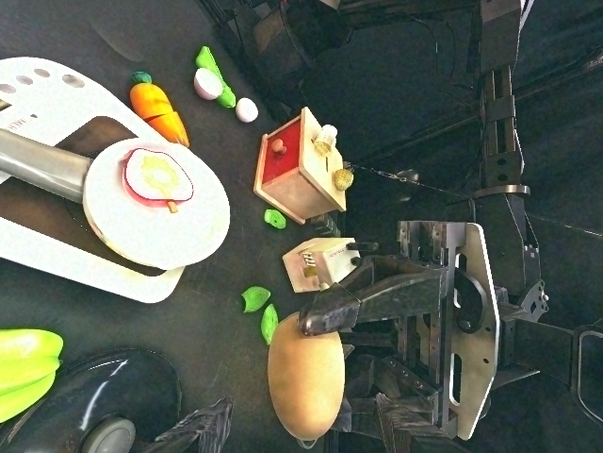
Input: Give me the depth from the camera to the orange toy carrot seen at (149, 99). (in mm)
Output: The orange toy carrot seen at (149, 99) has a depth from the camera of 226 mm.
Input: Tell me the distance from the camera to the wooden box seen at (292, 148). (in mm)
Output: The range from the camera to the wooden box seen at (292, 148) is 369 mm.
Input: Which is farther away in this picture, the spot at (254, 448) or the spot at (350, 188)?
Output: Comparing the spot at (350, 188) and the spot at (254, 448), the more distant object is the spot at (350, 188).
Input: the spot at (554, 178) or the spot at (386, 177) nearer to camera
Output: The nearer to the camera, of the spot at (554, 178) and the spot at (386, 177), is the spot at (554, 178).
